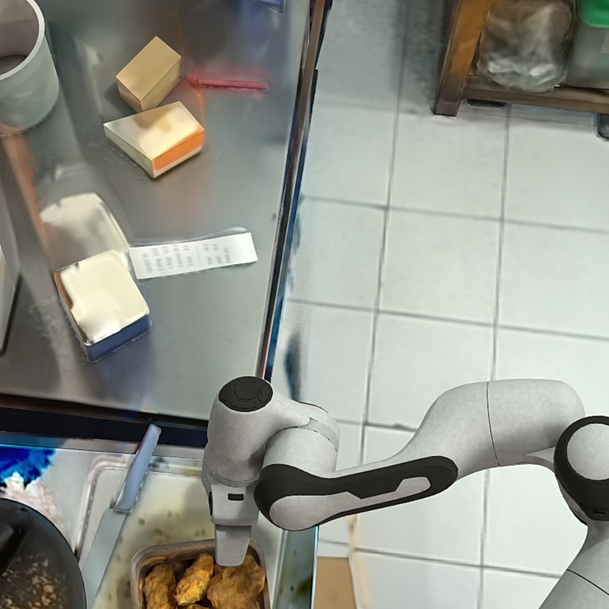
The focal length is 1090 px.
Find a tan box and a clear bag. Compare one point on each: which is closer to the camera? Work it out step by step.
Tan box: pixel (161, 58), depth ≈ 199.1 cm
Clear bag: pixel (508, 58), depth ≈ 276.0 cm
Compare the depths: 199.1 < 276.0
Answer: tan box
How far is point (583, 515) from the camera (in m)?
1.305
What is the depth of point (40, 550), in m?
1.616
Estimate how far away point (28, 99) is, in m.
1.926
